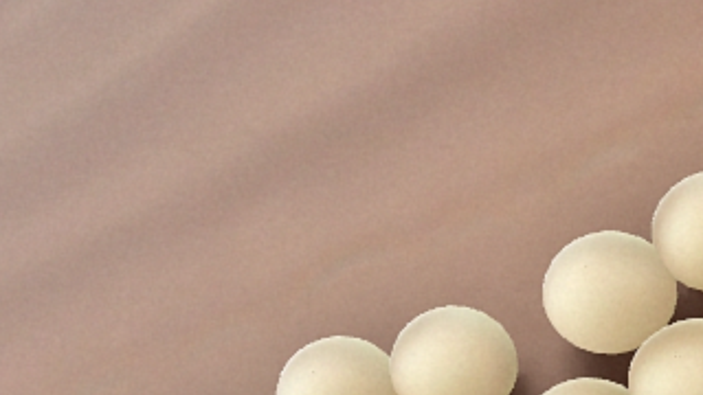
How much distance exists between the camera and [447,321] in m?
0.219

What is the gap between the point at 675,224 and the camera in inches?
8.33

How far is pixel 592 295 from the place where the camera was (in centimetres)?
21.2

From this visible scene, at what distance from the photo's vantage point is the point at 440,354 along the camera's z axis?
21.7 cm

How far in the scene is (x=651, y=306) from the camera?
8.36 inches

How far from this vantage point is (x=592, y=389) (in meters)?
0.207

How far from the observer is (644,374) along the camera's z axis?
0.672 ft

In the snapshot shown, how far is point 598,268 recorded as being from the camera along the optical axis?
0.213m

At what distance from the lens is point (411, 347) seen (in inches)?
8.64
